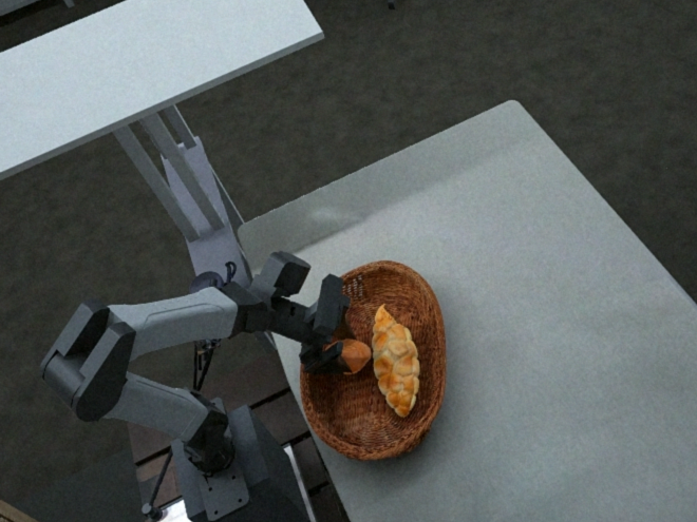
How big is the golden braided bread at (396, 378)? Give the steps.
Real span: about 17.0 cm
Opposite edges: (392, 317), (400, 416)
Span in pixels = sqrt((400 - 392)^2 + (416 - 317)^2) = 99 px
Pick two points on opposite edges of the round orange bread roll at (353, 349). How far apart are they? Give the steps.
Real span: about 5.3 cm
Opposite edges: (347, 339), (364, 365)
Span in pixels = sqrt((364 - 347)^2 + (365 - 339)^2) = 31 px
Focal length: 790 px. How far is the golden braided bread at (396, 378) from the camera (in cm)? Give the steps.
Distance from the camera = focal length * real span / span in pixels = 790 * 17.0 / 99 = 135.7 cm
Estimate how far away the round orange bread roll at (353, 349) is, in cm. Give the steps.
Distance from the camera = focal length * real span / span in pixels = 790 * 5.3 / 31 = 135.1 cm
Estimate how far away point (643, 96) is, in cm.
270.7
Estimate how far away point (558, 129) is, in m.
2.688
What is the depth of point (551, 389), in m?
1.263
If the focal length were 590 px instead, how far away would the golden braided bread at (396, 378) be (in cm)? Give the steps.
Distance from the camera = focal length * real span / span in pixels = 590 * 17.0 / 99 = 101.3 cm
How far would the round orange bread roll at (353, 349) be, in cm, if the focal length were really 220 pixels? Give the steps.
Distance from the camera = focal length * real span / span in pixels = 220 * 5.3 / 31 = 37.6 cm
